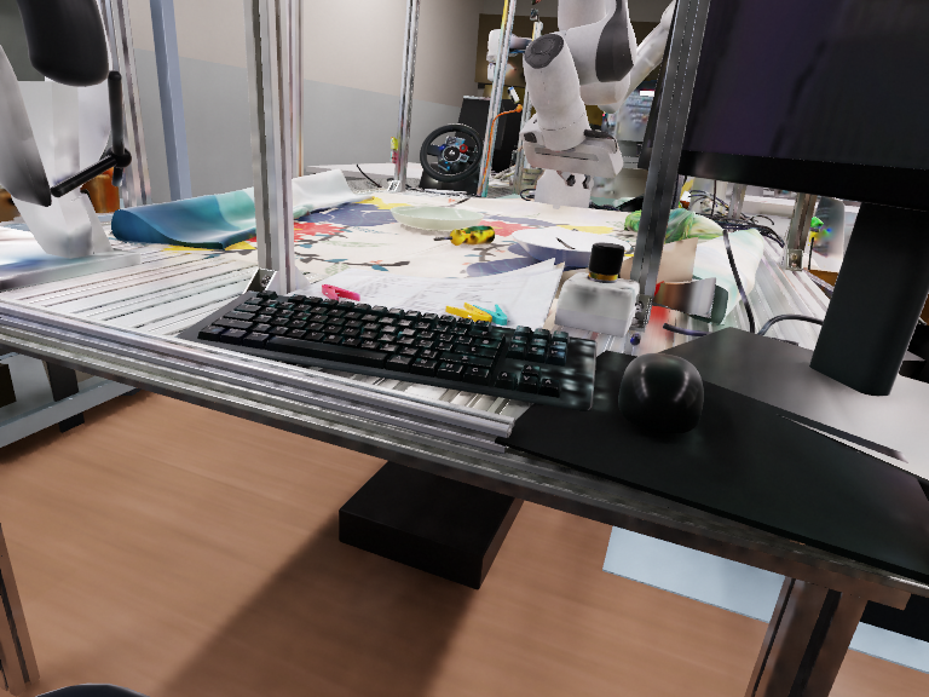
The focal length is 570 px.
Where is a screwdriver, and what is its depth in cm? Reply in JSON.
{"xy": [462, 235], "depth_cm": 101.1}
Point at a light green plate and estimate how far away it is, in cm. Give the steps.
Pixel: (430, 223)
Endpoints: (394, 218), (482, 218)
Size in the image = 482 - 394 = 88 px
Physical size ≈ 18.1 cm
Depth = focal length * physical size / size in the image = 570 * 18.1 / 88 = 117.2 cm
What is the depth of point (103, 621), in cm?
110.6
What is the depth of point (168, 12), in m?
1.776
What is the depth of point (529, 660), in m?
1.096
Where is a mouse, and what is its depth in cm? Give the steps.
Pixel: (665, 396)
Endpoints: (620, 384), (703, 401)
Size in the image = sqrt((703 - 620)^2 + (401 - 384)^2) = 85 px
Physical size ≈ 5.8 cm
Depth = focal length * physical size / size in the image = 570 * 5.8 / 85 = 38.9 cm
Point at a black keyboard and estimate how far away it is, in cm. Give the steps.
Pixel: (478, 356)
Endpoints: (214, 311), (594, 375)
Size in the image = sqrt((594 - 214)^2 + (375 - 311)^2) = 385 px
Physical size ≈ 35.5 cm
Depth = focal length * physical size / size in the image = 570 * 35.5 / 385 = 52.6 cm
